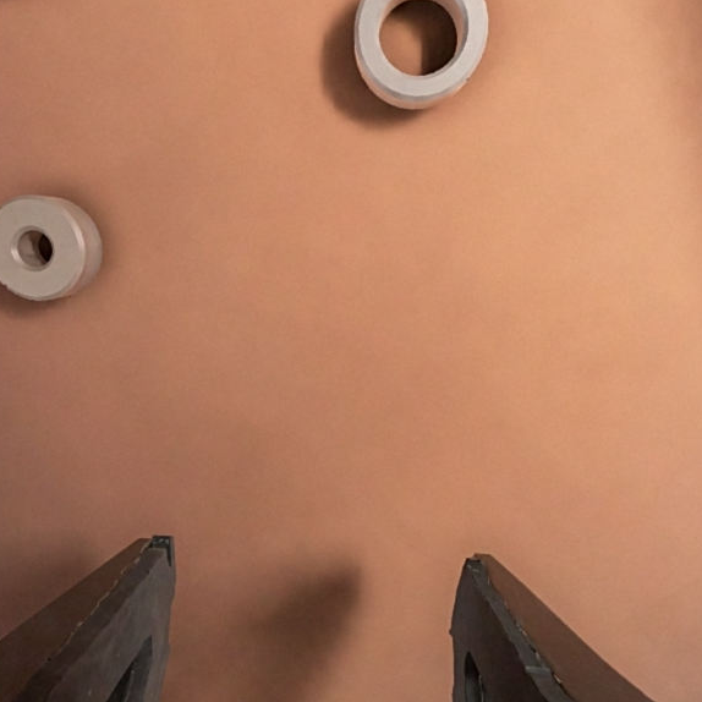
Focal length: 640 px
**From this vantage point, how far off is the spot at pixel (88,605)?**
7 centimetres.

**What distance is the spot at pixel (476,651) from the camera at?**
8 centimetres.

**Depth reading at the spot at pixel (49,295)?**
10 centimetres.

